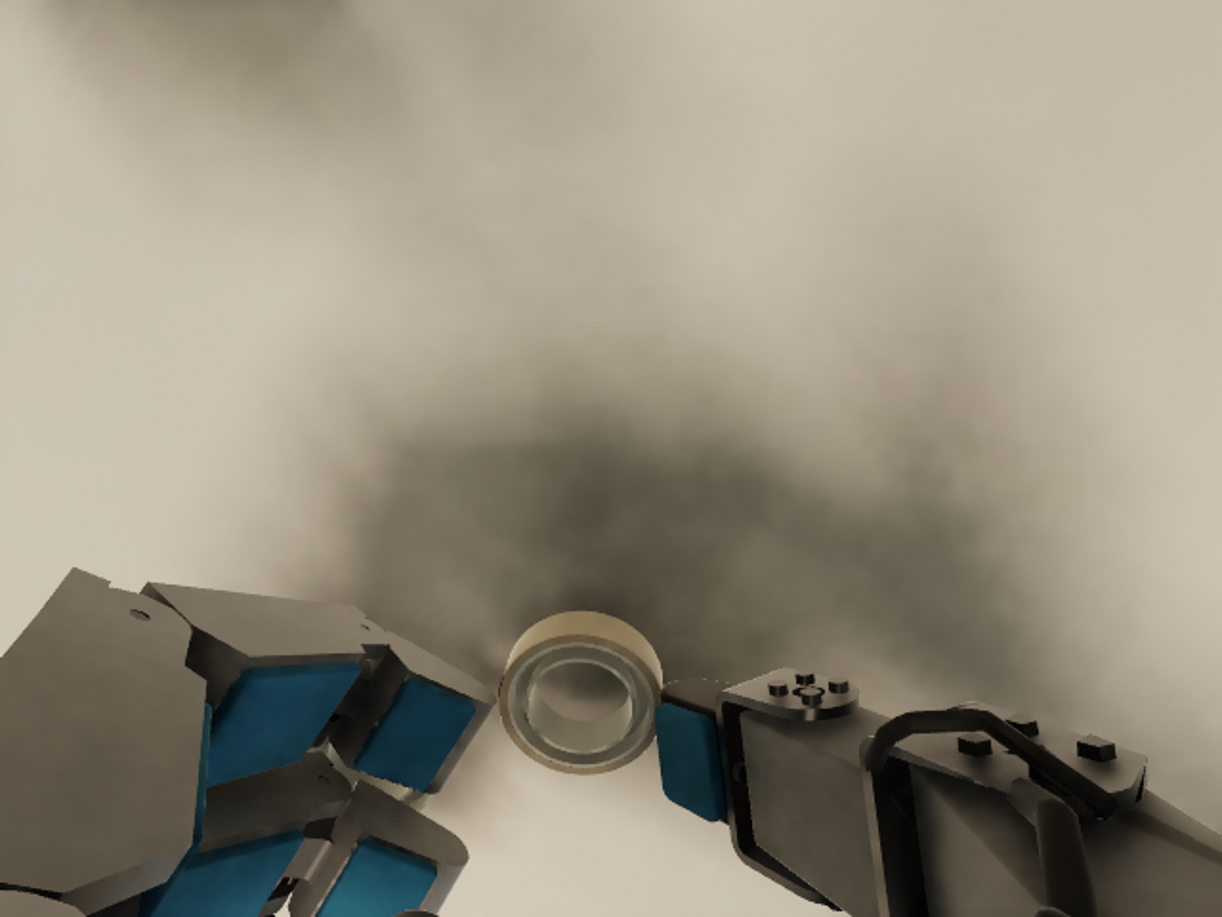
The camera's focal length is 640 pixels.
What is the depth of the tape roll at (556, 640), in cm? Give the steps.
Physical size: about 4.2 cm
Edges: (570, 773), (589, 611)
Size in pixels = sqrt((589 - 570)^2 + (773 - 611)^2) = 163 px
Depth = focal length * physical size / size in pixels = 640 * 4.2 / 163 = 16.5 cm
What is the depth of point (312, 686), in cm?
11.9
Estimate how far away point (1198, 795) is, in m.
0.185
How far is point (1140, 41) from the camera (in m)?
0.135
